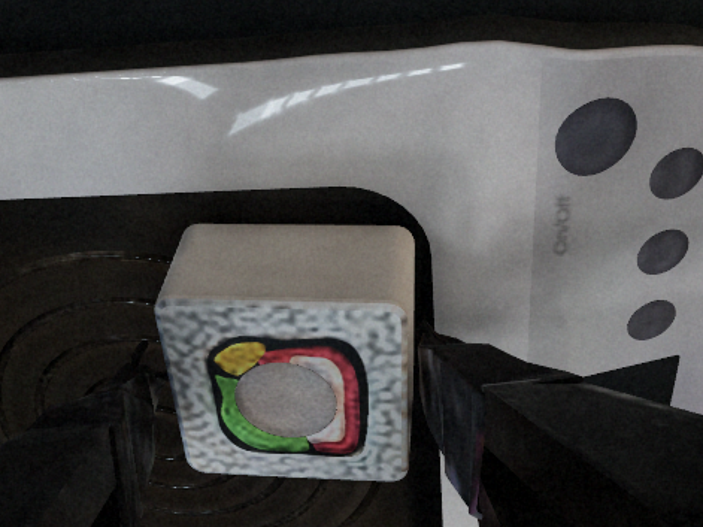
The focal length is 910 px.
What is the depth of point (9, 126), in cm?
14.2
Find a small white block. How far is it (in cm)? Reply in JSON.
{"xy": [248, 368], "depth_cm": 13.8}
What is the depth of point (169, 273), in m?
0.137
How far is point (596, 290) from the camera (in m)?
0.151
